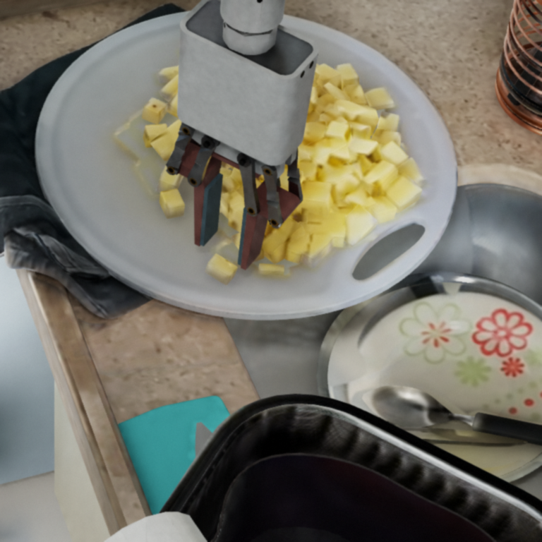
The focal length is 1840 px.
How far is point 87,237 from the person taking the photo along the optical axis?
4.446 ft

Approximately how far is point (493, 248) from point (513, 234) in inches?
0.90

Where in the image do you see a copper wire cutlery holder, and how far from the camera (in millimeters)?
(533, 106), 1494 millimeters

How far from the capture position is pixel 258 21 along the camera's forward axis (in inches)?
44.76

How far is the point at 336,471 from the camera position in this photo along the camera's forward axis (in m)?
1.153

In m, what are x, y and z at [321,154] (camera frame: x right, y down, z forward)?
(0.038, -0.087, 1.386)

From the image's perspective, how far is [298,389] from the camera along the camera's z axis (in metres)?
1.475

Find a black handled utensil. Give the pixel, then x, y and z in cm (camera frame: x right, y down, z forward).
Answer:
(459, 437), at (14.5, 12.8, 141.3)

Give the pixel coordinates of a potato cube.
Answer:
(219, 267)

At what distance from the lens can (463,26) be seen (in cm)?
156.4

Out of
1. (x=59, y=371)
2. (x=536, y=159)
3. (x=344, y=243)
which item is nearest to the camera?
(x=59, y=371)

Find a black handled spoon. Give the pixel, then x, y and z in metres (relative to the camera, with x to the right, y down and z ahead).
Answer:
(410, 408), at (0.110, 0.108, 1.446)

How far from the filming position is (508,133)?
1.483 m

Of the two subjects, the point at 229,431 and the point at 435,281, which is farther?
the point at 435,281

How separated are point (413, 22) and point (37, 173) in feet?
1.208

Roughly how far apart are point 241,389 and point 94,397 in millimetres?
106

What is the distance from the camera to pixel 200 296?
1.330m

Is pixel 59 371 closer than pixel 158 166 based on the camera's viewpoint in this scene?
Yes

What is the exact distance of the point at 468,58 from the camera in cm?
153.9

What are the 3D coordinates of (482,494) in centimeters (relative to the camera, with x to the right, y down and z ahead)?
(12.9, 13.7, 112.6)

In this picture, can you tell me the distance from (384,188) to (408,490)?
327mm
